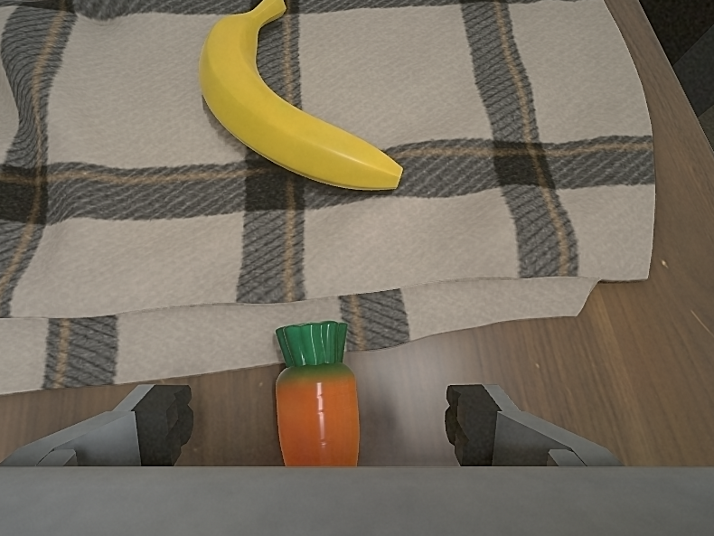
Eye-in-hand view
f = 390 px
Using depth, how far is the orange toy carrot at (312, 357) from the yellow toy banana at (344, 165)?
A: 0.299 m B: 0.106 m C: 0.178 m
Answer: B: 0.106 m
Tell which is farther away: the yellow toy banana at (344, 165) or the orange toy carrot at (312, 357).
A: the yellow toy banana B: the orange toy carrot
Answer: A: the yellow toy banana
distance camera pixel (461, 455)
A: 0.167 m B: 0.044 m C: 0.069 m D: 0.108 m
Answer: D: 0.108 m
How far off is pixel (698, 491) from pixel (296, 404)?
A: 0.132 m B: 0.445 m C: 0.242 m
Answer: A: 0.132 m
